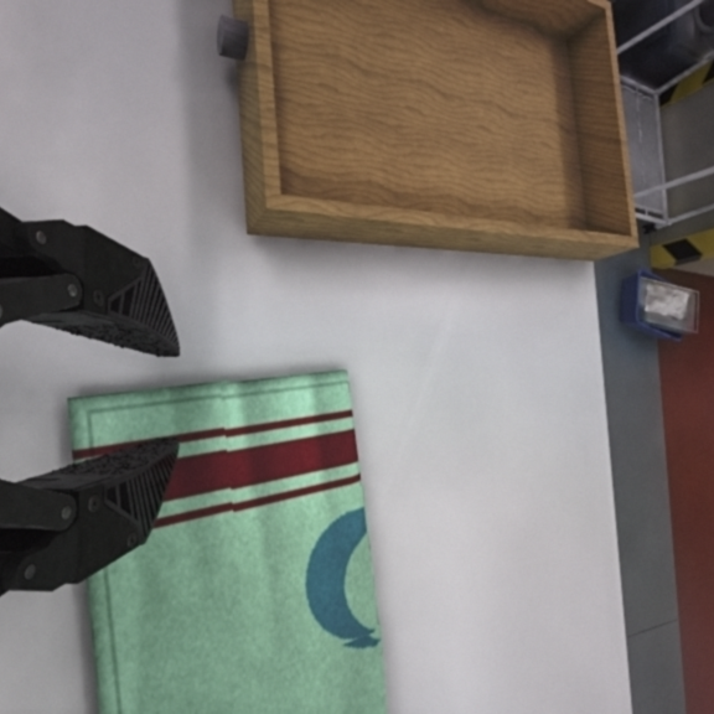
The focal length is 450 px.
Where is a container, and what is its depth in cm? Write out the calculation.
Position in the image: (666, 320)
Opposite edges: (621, 291), (697, 323)
Span in the image = √((697 - 621)² + (323 - 291)²) = 82 px
Actual span ≈ 30.5 cm
Depth = focal length × actual span / span in the image = 450 × 30.5 / 82 = 167.4 cm
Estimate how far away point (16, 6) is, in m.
0.216
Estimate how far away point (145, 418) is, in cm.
21.6
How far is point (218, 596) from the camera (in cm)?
22.3
